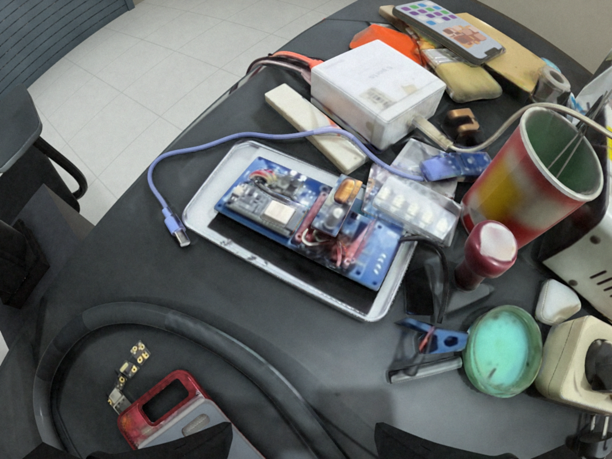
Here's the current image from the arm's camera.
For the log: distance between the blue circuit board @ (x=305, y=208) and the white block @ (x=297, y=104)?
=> 111 millimetres
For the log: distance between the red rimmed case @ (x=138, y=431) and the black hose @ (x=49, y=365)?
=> 89 millimetres
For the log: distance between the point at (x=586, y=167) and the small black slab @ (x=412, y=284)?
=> 155 millimetres
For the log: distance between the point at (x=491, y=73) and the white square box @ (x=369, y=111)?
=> 212 millimetres
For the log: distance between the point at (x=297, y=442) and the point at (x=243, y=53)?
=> 1702 millimetres
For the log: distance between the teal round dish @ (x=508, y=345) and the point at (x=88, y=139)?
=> 1705 millimetres
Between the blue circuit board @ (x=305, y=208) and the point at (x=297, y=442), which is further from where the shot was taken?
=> The blue circuit board @ (x=305, y=208)
